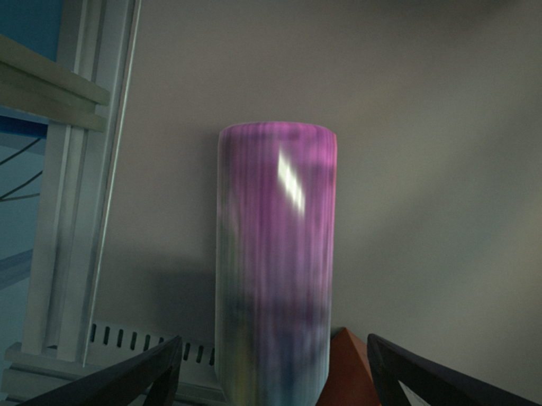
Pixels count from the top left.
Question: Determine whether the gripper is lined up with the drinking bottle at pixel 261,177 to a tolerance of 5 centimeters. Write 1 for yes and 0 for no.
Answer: 0

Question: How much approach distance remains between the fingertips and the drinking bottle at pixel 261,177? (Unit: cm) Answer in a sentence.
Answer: In the gripper's forward direction, the gap from the tips to the drinking bottle at pixel 261,177 measures 0.5 centimeters.

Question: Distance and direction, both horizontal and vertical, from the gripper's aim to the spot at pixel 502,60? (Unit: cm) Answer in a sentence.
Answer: Aiming the tool tip at the spot at pixel 502,60 without moving forward requires 16.5 centimeters to the right and 17.0 centimeters up.

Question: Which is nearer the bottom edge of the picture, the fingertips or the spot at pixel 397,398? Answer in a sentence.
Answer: The spot at pixel 397,398 is nearer the bottom of the picture than the fingertips.

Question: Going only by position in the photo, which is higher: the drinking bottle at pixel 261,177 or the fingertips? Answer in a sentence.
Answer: In the photo, the drinking bottle at pixel 261,177 appears higher than the fingertips.

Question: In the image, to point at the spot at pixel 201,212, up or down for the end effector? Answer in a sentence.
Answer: In my own camera frame, to point at the spot at pixel 201,212 I have to go up.

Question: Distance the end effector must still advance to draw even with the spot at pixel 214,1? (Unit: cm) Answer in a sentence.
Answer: Projected onto the approach axis, the distance from the fingertips to the spot at pixel 214,1 comes to 7.5 centimeters.

